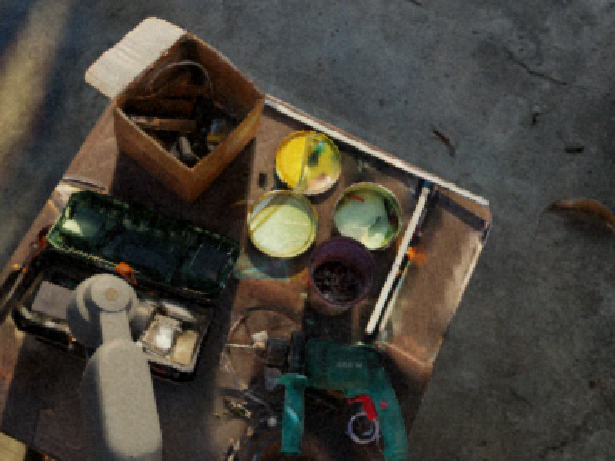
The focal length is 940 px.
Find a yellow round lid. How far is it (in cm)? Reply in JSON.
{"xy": [301, 156], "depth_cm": 182.5}
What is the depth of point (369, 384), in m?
1.610
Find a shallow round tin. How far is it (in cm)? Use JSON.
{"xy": [344, 218], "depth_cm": 178.4}
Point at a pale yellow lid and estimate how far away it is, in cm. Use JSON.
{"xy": [284, 236], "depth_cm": 175.6}
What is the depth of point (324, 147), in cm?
183.8
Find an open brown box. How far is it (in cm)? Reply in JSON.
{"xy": [221, 125], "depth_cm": 176.9}
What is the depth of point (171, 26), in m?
1.708
